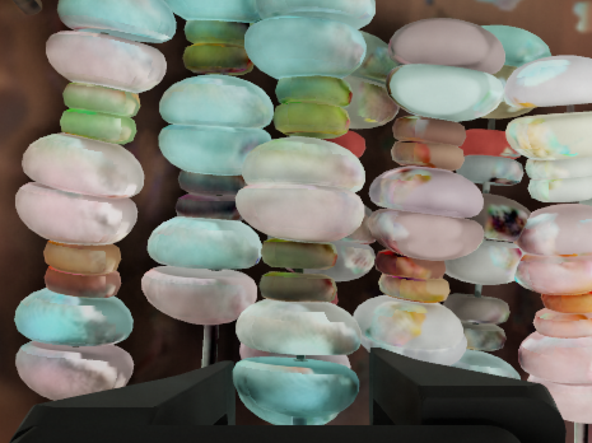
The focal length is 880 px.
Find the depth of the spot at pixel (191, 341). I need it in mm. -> Looks like 228mm.
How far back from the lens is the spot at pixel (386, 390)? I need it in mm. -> Estimated at 160mm.
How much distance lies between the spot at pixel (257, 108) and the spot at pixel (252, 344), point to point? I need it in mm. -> The distance is about 53mm.
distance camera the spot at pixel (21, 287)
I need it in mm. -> Looks like 220mm.
